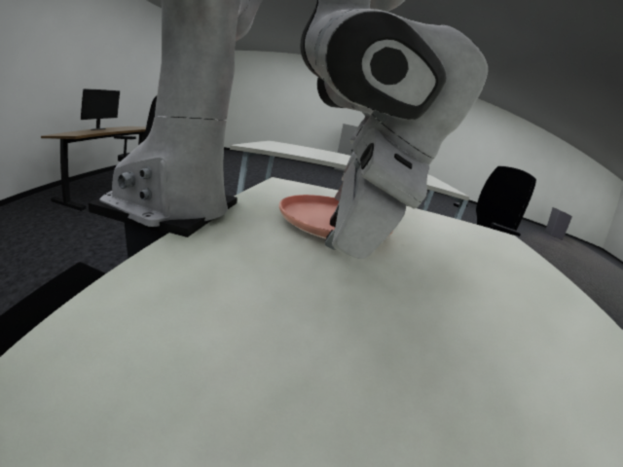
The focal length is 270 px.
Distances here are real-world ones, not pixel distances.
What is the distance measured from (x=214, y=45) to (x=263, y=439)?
0.391 m

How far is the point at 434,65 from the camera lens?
0.183m

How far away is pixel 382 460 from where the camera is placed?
0.112 metres

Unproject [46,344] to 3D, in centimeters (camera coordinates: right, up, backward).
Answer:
(-19.1, -8.0, -11.8)

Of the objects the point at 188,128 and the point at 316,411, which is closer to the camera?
the point at 316,411

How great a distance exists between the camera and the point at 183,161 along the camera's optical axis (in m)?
0.320

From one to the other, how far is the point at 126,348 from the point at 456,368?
0.835 feet

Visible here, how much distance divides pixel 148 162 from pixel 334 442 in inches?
14.55

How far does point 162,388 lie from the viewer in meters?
0.130

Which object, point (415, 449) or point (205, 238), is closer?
point (415, 449)

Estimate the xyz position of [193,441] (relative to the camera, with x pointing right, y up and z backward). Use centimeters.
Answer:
(-6.3, -11.0, -10.5)

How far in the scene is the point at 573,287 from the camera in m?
0.388

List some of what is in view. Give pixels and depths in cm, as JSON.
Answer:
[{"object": "chair", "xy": [497, 226], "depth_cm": 162.2}]

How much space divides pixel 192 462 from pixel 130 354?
88 millimetres

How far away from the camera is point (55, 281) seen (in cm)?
39.4

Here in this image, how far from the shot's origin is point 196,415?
0.121 meters

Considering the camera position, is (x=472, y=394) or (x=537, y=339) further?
(x=537, y=339)

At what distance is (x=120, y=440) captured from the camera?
0.291ft
